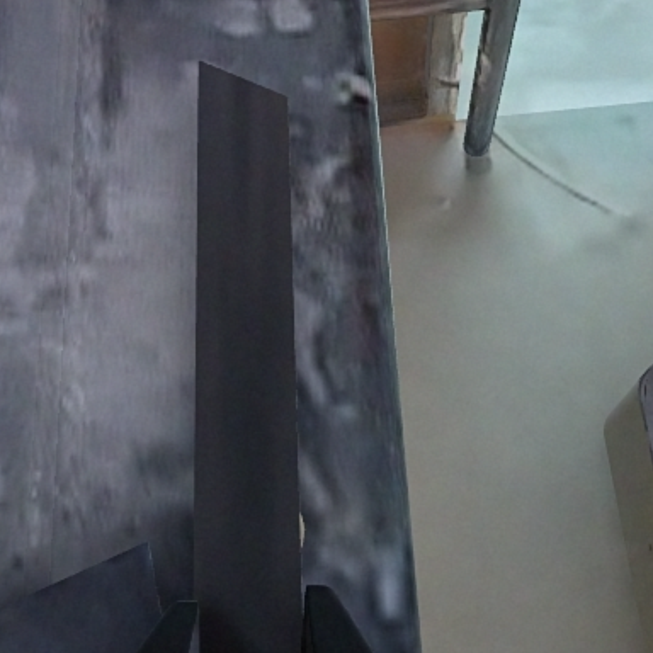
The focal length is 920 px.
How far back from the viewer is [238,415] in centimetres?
12.2

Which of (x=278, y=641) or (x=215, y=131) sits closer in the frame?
(x=278, y=641)

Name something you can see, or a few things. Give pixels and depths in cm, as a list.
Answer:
- dark grey knife blade (244, 165): 13.3 cm

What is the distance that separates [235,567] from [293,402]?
0.073ft

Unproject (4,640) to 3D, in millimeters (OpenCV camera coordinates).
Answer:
(-45, 44, 126)

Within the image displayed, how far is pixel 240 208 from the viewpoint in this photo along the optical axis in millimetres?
131

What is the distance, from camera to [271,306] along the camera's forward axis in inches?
4.97

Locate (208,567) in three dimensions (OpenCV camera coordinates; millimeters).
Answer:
(-15, 30, 116)

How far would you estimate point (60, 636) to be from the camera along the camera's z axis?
0.417 ft

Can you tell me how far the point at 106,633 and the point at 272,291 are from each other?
2.11 inches

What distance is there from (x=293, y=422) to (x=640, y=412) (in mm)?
1072

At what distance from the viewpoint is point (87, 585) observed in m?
0.130

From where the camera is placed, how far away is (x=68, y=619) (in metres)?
0.128

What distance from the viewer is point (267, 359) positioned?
0.124 meters

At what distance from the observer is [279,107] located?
0.136m
